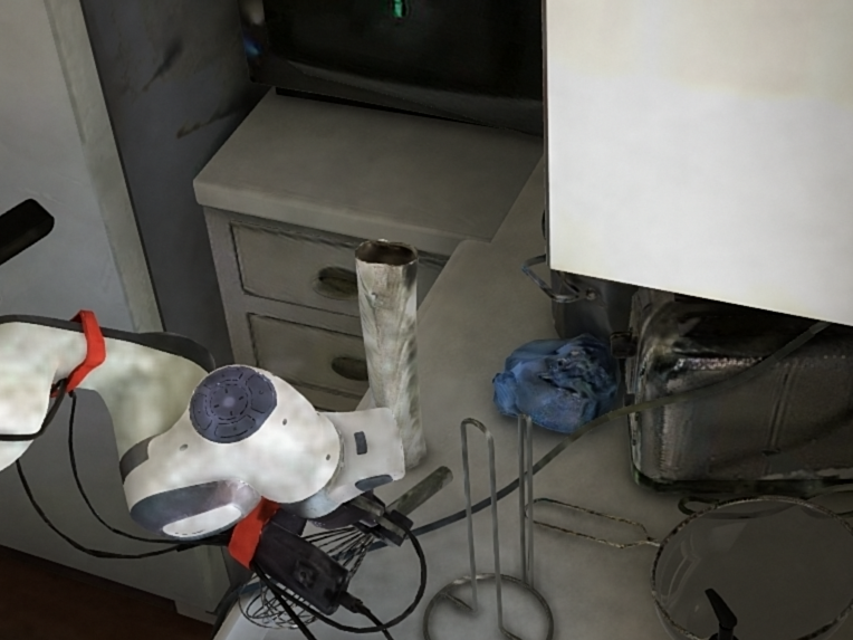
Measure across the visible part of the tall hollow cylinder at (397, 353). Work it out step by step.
Real size: about 5.2 cm
Edge pixels: (366, 355), (417, 353)
Apparent size = sqrt((417 - 366)^2 + (355 - 353)^2) = 51 px
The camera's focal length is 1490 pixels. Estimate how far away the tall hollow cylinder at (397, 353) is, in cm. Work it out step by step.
Depth = focal length * real size / apparent size = 1490 * 5.2 / 51 = 151.9 cm
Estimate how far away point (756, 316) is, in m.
1.455
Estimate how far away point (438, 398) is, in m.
1.696
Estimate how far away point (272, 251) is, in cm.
210.5
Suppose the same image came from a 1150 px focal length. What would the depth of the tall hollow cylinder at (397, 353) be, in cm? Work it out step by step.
Depth = focal length * real size / apparent size = 1150 * 5.2 / 51 = 117.3 cm
